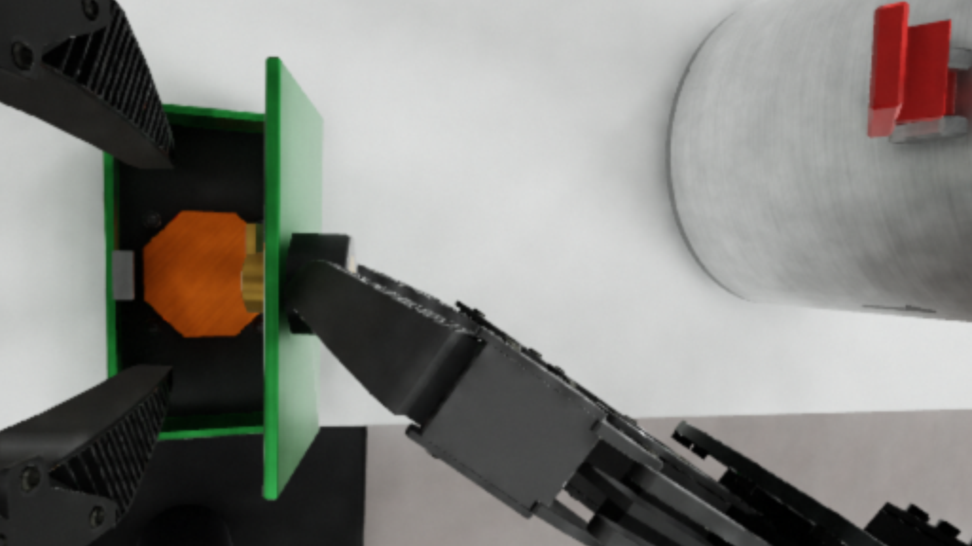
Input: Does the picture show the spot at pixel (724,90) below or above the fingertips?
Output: above
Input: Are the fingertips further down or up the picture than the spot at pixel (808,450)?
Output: up
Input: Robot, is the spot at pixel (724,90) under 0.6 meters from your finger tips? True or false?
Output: true
